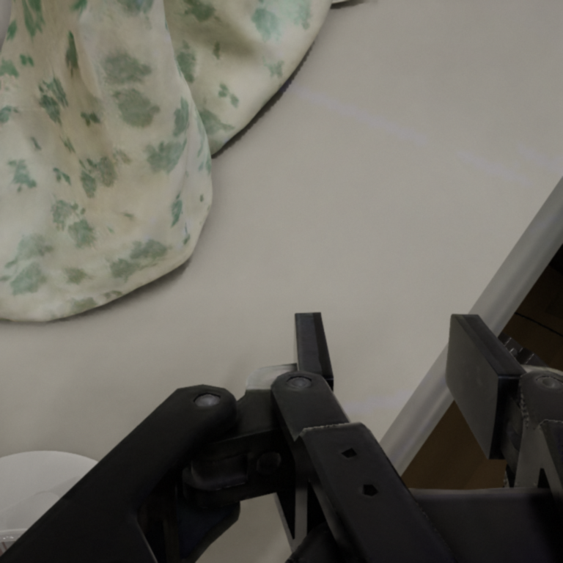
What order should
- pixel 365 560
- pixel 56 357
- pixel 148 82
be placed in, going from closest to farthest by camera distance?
pixel 365 560 → pixel 148 82 → pixel 56 357

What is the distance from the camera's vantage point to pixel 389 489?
86 mm

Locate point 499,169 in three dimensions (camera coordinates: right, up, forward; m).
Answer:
(0.107, 0.055, 0.297)

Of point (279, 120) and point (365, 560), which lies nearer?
point (365, 560)

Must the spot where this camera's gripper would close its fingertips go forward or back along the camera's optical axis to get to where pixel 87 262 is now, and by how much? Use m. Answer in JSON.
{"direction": "forward", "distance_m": 0.067}

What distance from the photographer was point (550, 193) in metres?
0.31

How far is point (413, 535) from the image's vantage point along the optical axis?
0.08 metres

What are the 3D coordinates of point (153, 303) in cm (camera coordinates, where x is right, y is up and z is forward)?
(-5.7, -1.0, 26.9)

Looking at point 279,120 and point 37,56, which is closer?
point 37,56

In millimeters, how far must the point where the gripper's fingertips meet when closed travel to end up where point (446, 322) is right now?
152

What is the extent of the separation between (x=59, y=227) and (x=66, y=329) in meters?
0.05

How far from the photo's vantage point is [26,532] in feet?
0.27

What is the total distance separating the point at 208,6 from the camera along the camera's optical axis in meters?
0.22

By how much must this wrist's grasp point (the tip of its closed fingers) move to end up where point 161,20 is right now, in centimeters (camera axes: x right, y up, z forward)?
(-6.2, 9.1, 0.2)

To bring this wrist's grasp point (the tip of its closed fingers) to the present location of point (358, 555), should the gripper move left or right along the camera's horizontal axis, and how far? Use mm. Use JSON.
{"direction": "left", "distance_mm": 19}

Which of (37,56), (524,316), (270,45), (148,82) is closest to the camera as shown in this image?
(148,82)

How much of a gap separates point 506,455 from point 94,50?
0.505 ft

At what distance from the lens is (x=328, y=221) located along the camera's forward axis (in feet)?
0.92

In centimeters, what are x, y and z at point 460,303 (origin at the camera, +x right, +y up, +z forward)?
(9.2, -1.1, 31.0)

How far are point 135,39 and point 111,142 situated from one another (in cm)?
3.8

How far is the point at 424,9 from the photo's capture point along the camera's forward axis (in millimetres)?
268

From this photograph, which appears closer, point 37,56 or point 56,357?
point 37,56

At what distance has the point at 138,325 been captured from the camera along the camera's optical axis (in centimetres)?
26.9

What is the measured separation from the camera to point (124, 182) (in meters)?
0.21

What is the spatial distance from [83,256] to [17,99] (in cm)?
6.2

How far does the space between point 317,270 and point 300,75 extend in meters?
0.09

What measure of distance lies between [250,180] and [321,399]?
166 millimetres
